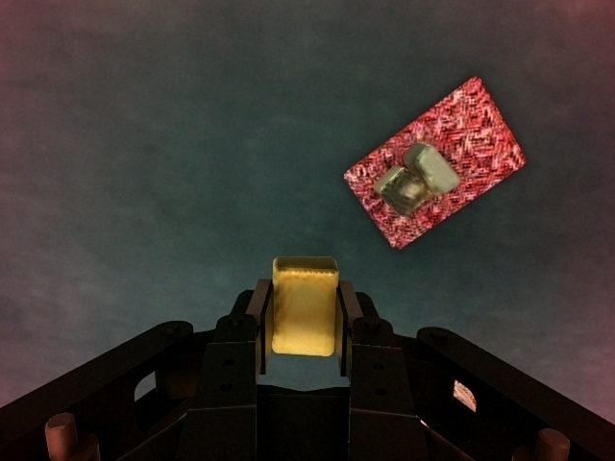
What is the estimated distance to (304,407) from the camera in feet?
0.260

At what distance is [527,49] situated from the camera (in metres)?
0.197

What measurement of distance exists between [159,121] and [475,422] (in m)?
0.192

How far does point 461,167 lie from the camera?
0.688ft

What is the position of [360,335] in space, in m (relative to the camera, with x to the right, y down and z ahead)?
(0.015, 0.030, 0.108)

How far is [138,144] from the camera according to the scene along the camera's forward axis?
0.663ft

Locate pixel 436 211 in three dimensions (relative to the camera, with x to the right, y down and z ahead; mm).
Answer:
(73, -11, 216)

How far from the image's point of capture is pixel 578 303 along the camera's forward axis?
0.238m

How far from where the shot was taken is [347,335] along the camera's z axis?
0.403 ft

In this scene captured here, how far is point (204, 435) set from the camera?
6.0 centimetres

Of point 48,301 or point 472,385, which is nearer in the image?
point 472,385

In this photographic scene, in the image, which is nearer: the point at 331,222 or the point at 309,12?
the point at 309,12

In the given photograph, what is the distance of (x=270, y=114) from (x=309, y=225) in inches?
2.57

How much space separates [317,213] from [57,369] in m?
0.197

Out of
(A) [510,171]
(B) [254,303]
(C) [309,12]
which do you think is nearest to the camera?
(B) [254,303]

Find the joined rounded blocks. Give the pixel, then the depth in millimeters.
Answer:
(424,178), 187 millimeters

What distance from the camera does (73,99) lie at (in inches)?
7.65

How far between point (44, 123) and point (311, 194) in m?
0.149

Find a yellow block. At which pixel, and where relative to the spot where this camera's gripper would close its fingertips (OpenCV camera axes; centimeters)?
[311, 301], offset (0.3, -0.4, -0.6)
